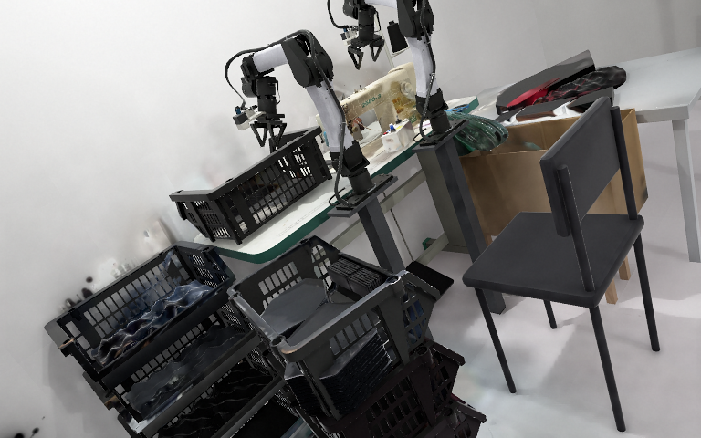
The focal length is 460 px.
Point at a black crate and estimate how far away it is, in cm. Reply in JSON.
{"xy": [222, 210], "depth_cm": 135.7}
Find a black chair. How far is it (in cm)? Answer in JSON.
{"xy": [584, 265], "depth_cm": 103.6}
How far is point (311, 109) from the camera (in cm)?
199.8
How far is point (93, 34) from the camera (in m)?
1.440
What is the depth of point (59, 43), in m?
1.382
